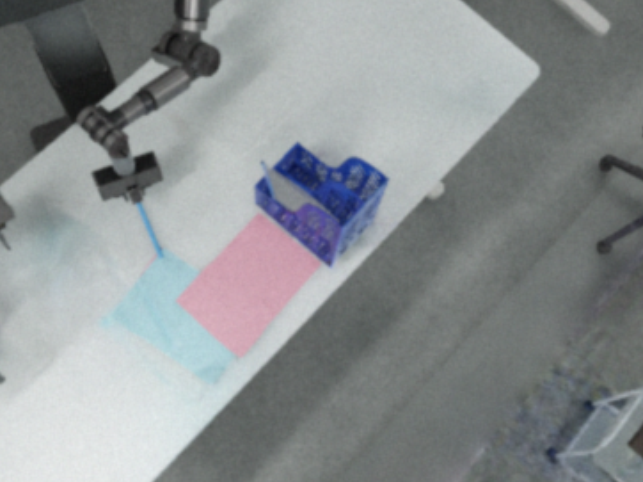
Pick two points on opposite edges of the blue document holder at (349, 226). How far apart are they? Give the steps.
Actual span ≈ 27.7 cm
Endpoints: (282, 157), (366, 229)
Span in the image = sqrt((366 - 282)^2 + (229 - 157)^2) = 111 px
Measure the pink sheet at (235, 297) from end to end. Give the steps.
Actual span ≈ 30.7 cm
Endpoints: (207, 330), (285, 239)
Span in the image = sqrt((285 - 207)^2 + (330 - 239)^2) = 120 px
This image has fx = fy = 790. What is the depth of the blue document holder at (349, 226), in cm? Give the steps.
Depth = focal length * actual span / span in the image = 790 * 27.7 / 111 = 197.1 cm
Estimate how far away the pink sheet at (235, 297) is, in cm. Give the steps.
Depth = focal length * actual span / span in the image = 790 * 30.7 / 120 = 202.1 cm
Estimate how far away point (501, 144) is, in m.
3.044
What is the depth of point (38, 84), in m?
2.886
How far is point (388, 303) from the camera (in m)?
2.814
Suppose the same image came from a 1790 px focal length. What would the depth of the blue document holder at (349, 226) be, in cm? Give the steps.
Depth = focal length * actual span / span in the image = 1790 * 27.7 / 111 = 446.7 cm
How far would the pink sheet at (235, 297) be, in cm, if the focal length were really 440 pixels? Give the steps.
Depth = focal length * actual span / span in the image = 440 * 30.7 / 120 = 112.6 cm
